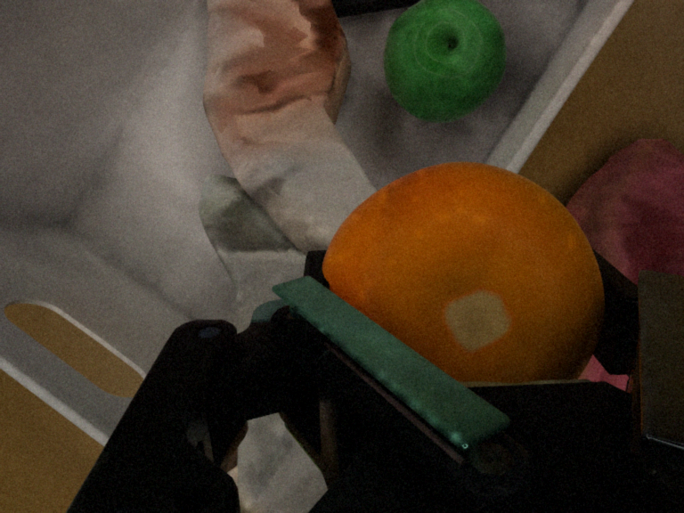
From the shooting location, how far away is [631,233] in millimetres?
317

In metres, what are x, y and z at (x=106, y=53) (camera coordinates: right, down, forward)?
(-0.160, -0.138, 0.366)

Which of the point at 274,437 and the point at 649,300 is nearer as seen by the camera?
the point at 649,300

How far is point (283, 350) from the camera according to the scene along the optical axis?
11.6 centimetres

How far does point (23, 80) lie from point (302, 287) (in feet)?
0.99

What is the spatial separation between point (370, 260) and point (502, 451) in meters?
0.06

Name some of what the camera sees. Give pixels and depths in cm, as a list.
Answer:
- green apple [435, 53]: 31.5 cm

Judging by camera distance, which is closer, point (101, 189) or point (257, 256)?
point (257, 256)

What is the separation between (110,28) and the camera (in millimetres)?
357

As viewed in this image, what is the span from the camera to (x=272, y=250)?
29.1 centimetres

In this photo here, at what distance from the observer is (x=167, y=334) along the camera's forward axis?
1.180ft

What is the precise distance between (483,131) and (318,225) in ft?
0.56

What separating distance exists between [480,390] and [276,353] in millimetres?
43

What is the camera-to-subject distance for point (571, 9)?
37.5 centimetres

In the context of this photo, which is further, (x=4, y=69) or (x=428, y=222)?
(x=4, y=69)

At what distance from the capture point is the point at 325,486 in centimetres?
23.7

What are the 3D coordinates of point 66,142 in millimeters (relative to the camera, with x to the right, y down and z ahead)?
(-195, -80, 381)

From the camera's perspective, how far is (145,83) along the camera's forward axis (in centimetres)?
41.1
